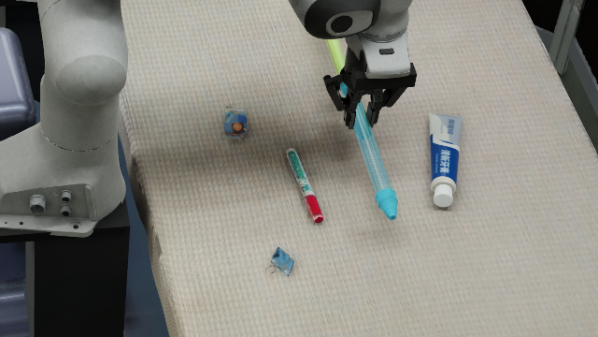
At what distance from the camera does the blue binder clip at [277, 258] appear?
Approximately 2.72 metres
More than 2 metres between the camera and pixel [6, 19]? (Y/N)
Y
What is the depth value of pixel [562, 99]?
Approximately 3.02 metres
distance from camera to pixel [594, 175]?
Approximately 2.92 metres
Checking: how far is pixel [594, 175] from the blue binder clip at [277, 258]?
Approximately 0.54 metres
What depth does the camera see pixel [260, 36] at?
Approximately 3.05 metres
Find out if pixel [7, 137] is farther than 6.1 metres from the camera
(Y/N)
N
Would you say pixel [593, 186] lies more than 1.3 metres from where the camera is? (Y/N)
Y
